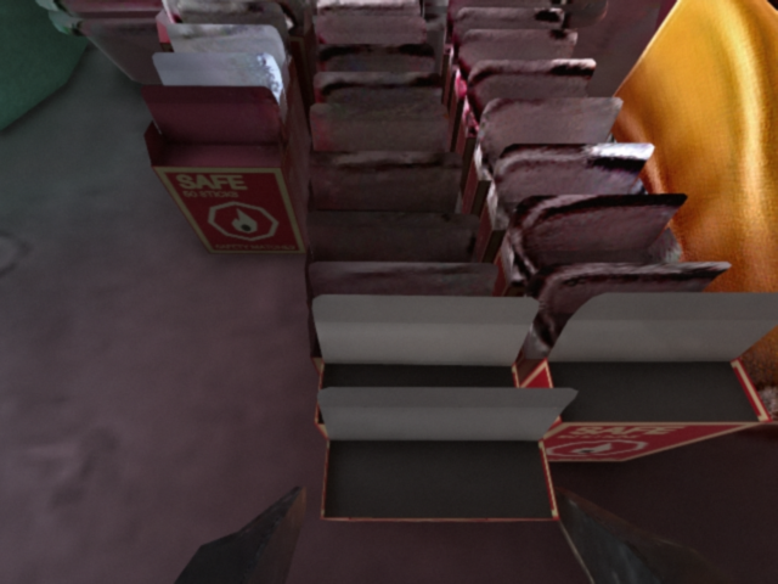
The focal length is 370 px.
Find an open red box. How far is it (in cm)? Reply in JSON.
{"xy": [456, 448], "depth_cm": 10.2}
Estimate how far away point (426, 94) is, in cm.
17.6
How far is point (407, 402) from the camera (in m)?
0.084
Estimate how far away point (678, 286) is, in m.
0.124
